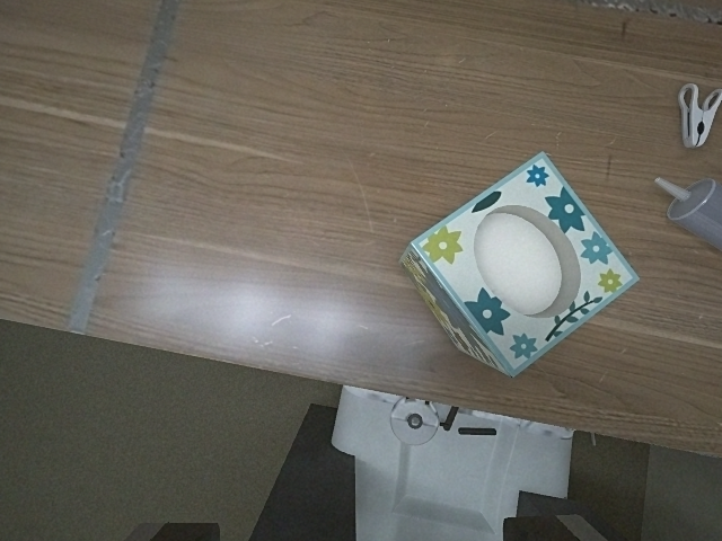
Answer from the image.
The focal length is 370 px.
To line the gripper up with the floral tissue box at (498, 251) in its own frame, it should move 10.2 cm right and 9.0 cm up.
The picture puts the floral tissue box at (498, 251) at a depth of 27.1 cm.
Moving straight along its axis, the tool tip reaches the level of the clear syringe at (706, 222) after 25.7 cm.
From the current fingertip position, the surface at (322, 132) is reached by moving 3.6 cm left, 23.2 cm up and 29.2 cm forward.
